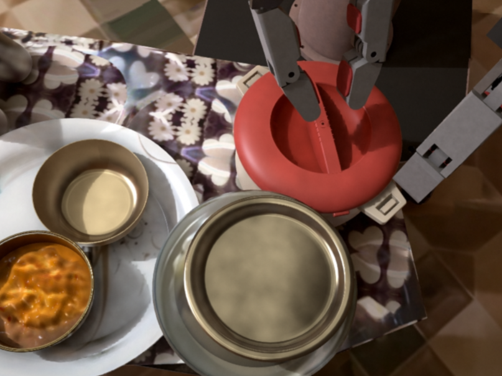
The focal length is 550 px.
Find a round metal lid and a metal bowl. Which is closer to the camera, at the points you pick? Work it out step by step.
Round metal lid: pixel (255, 251), depth ≈ 49.8 cm
Metal bowl: pixel (104, 191), depth ≈ 64.8 cm
Compare the depths: 49.8 < 64.8
Closer to the camera: round metal lid
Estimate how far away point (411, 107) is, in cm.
95.7
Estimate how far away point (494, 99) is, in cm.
43.3
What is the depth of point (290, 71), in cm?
49.7
